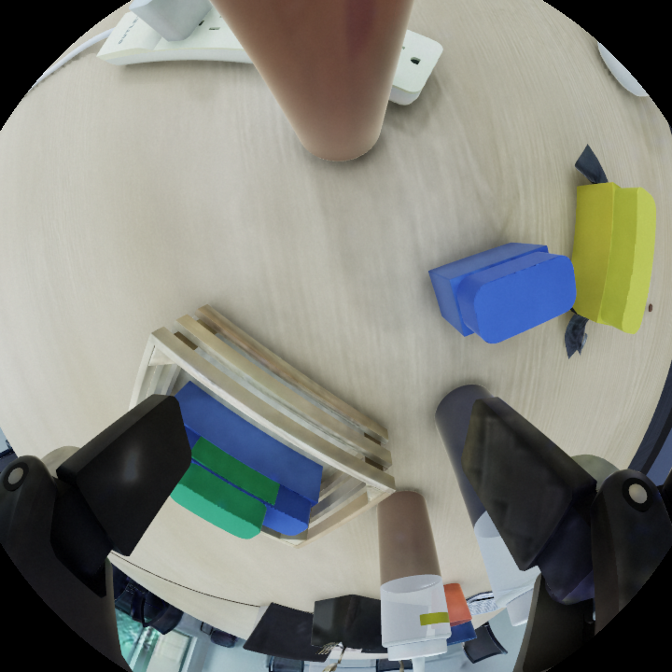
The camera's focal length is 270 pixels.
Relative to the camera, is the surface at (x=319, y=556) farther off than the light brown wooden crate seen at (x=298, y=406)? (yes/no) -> yes
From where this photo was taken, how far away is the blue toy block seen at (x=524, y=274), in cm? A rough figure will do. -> 9 centimetres
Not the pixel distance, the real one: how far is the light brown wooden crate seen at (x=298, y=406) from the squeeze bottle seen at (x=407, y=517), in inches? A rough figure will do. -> 6 inches
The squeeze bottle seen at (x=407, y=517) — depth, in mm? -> 186 millimetres
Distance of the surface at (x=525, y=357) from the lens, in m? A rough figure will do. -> 0.17 metres
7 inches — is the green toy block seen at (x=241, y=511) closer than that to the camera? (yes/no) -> yes
